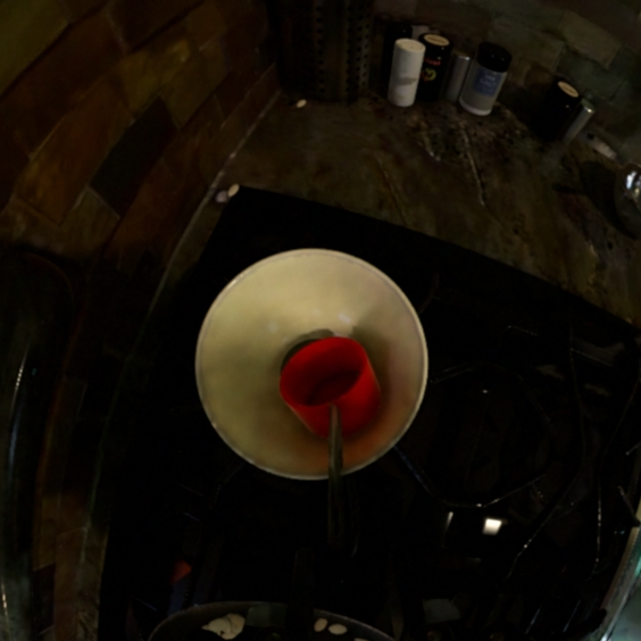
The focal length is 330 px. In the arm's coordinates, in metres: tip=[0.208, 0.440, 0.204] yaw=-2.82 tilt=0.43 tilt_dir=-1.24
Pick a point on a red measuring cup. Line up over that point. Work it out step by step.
Red measuring cup: at (319, 402)
Where the gripper would land: (343, 485)
Offset right in the image: about -0.016 m
Offset up in the image: about 0.067 m
Image right, in the arm's axes = (cos(yaw), sin(yaw)) = (cos(-2.82), sin(-2.82)) = (-0.949, -0.316)
Image up, in the arm's axes = (-sin(yaw), cos(yaw)) = (0.316, -0.949)
Move = offset right * image right + offset up * image up = -0.016 * (-0.949, -0.316) + 0.067 * (0.316, -0.949) = (0.036, -0.059) m
Goal = tip + move = (0.208, 0.440) + (0.036, -0.059) = (0.244, 0.381) m
Distance to move = sqrt(0.036^2 + (-0.059)^2) = 0.069 m
Lined up already (within 0.02 m)? 0.069 >= 0.02, so no
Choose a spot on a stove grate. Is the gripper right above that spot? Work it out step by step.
Stove grate: at (479, 364)
Where the gripper would land: (343, 485)
Offset right in the image: about 0.097 m
Offset up in the image: about 0.093 m
Image right, in the arm's axes = (cos(yaw), sin(yaw)) = (cos(-2.82), sin(-2.82)) = (-0.949, -0.316)
Image up, in the arm's axes = (-sin(yaw), cos(yaw)) = (0.316, -0.949)
Move = offset right * image right + offset up * image up = 0.097 * (-0.949, -0.316) + 0.093 * (0.316, -0.949) = (-0.063, -0.119) m
Goal = tip + move = (0.208, 0.440) + (-0.063, -0.119) = (0.145, 0.321) m
Distance to move = sqrt((-0.063)^2 + (-0.119)^2) = 0.135 m
Lined up (within 0.02 m)? 0.135 >= 0.02, so no
